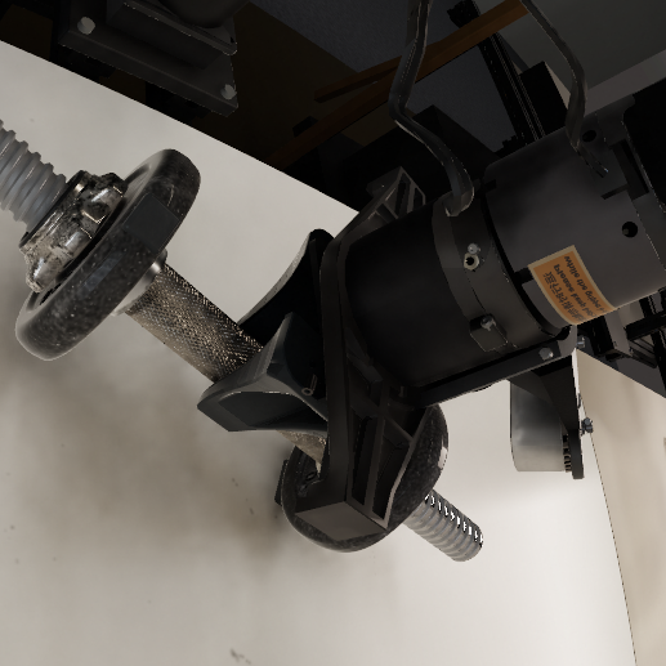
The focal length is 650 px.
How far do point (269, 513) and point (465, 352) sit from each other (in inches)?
6.29

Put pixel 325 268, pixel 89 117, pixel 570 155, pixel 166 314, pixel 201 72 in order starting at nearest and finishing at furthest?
pixel 570 155 < pixel 325 268 < pixel 166 314 < pixel 89 117 < pixel 201 72

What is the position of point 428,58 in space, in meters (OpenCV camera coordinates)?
(0.172, -0.491, 1.094)

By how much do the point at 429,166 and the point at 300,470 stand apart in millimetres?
1220

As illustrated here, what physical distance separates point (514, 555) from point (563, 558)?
0.361 feet

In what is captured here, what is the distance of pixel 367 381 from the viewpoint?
0.687ft

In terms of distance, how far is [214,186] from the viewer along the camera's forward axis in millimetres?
376

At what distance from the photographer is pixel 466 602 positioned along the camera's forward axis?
1.386 feet

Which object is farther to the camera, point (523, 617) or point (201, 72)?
point (523, 617)

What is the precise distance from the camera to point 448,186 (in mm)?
1398

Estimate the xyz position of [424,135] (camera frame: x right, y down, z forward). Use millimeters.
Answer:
(23, -48, 155)

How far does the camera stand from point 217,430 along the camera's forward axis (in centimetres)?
31.0

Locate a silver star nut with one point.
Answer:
(88, 193)

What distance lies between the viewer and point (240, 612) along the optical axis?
279 millimetres

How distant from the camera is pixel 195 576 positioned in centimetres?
26.8

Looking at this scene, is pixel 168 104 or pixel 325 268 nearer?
pixel 325 268

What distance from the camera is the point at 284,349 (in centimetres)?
20.9

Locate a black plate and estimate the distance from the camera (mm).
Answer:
[126,224], 193 mm

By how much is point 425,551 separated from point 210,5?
1.166 ft
